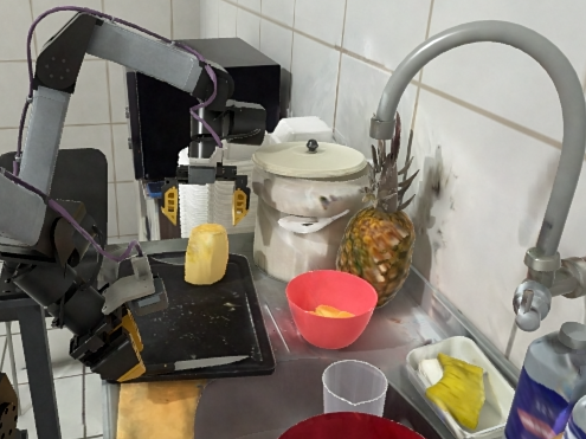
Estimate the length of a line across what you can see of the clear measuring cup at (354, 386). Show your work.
Actual size ≈ 8.7 cm
Edges: (323, 385), (387, 389)
Apparent size = √((387 - 323)² + (389 - 385)²) = 64 px
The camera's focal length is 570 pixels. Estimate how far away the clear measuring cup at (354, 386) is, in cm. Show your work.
Depth = focal length × actual size / apparent size = 570 × 8.7 / 64 = 77.5 cm
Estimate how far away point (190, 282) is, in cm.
99.3
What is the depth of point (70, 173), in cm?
210.0
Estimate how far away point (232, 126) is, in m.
0.99
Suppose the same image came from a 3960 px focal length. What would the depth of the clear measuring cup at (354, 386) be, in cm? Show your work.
Depth = focal length × actual size / apparent size = 3960 × 8.7 / 64 = 538.3 cm
